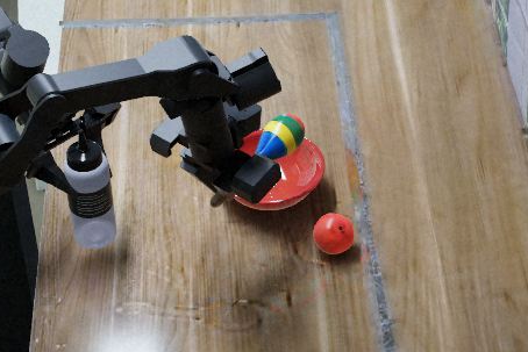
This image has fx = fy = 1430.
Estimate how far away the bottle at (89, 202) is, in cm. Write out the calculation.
Actual span ≈ 6.0 cm
Opposite edges: (68, 205), (112, 199)
Span in pixels = √((112 - 68)² + (205 - 199)²) = 44 px
Distance from the camera = focal length × actual span / span in pixels = 1430 × 6.0 / 44 = 195.0 cm
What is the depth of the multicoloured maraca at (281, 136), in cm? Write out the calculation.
Actual span ≈ 5.6 cm
Opposite edges: (264, 129), (301, 144)
Span in pixels = √((301 - 264)² + (144 - 129)²) = 40 px
Distance from the camera = focal length × actual span / span in pixels = 1430 × 5.6 / 40 = 200.2 cm
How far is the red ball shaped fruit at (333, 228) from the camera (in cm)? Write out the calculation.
Actual span ≈ 5.7 cm
Opposite edges: (333, 213), (333, 254)
Span in pixels = 254 - 213 = 41 px
Distance from the camera = focal length × actual span / span in pixels = 1430 × 5.7 / 41 = 198.8 cm
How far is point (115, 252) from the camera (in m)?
2.053
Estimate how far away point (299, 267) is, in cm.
202.0
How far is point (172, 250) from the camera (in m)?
2.053
